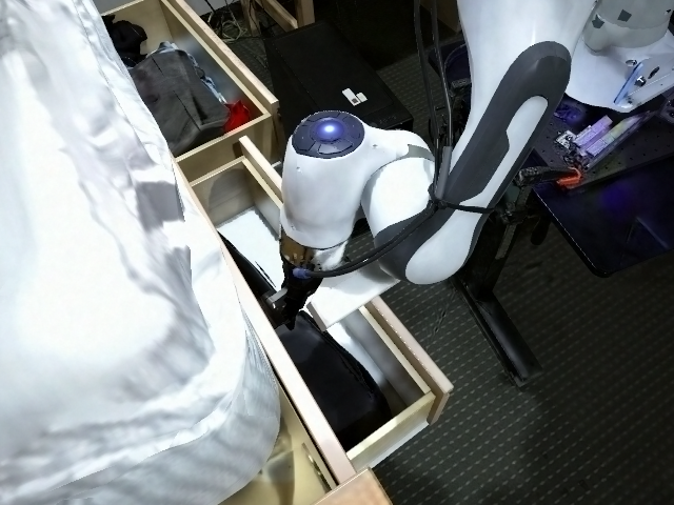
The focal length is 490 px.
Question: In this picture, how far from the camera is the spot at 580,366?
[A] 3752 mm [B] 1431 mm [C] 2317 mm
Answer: [B]

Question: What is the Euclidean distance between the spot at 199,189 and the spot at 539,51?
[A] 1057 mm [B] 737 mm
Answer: [B]

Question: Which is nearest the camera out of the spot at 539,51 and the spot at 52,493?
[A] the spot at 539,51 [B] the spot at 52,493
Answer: [B]

